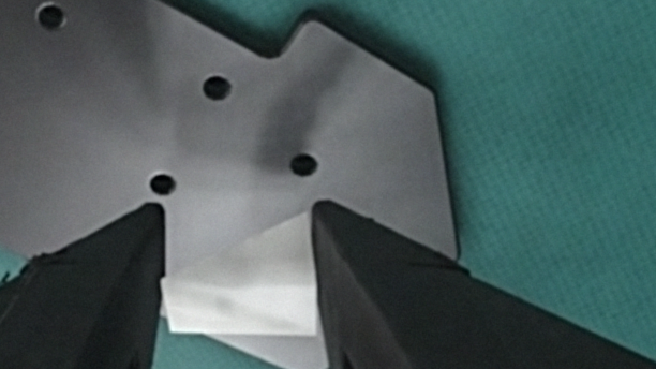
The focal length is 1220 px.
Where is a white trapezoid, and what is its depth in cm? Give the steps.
Pixel: (220, 301)
Endpoints: (172, 274), (315, 274)
Span in pixels = 315 - 172 = 143 px
Real span ≈ 1.8 cm
Depth = focal length · real span / span in pixels = 1220 · 1.8 / 143 = 15.4 cm
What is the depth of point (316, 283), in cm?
15.7
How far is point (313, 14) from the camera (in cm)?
16.2
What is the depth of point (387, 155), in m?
0.174
